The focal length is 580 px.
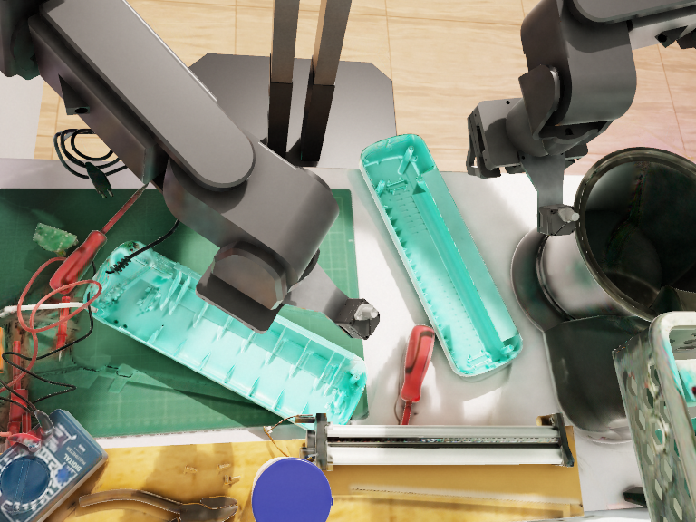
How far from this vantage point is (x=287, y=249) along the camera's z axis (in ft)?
1.186

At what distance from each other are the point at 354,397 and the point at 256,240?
378 mm

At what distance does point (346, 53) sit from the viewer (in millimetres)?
2057

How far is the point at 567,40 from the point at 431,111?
1634 millimetres

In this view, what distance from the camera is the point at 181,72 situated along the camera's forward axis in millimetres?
350

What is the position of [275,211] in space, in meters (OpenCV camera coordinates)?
(-0.045, -0.031, 0.363)

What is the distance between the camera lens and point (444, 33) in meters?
2.151

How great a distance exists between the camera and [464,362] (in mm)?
733

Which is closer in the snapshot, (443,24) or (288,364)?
(288,364)

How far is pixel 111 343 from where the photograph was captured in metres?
0.677

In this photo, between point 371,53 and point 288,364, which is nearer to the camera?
point 288,364

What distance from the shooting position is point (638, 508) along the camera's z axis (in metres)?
0.696

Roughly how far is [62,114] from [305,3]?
36.42 inches

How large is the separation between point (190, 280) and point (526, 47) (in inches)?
17.70

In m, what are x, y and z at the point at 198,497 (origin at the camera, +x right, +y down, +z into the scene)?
(-0.150, 0.236, 0.580)

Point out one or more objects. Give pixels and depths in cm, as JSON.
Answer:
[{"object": "red screwdriver", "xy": [415, 351], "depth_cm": 70.1}, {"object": "long narrow bar", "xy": [319, 449], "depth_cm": 58.0}, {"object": "black power cord", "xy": [103, 182], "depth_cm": 72.3}, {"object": "dark cutting pliers", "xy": [222, 514], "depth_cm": 56.9}, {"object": "teal housing", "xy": [431, 207], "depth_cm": 79.7}]

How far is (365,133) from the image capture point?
5.479 feet

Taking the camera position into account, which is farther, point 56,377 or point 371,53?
point 371,53
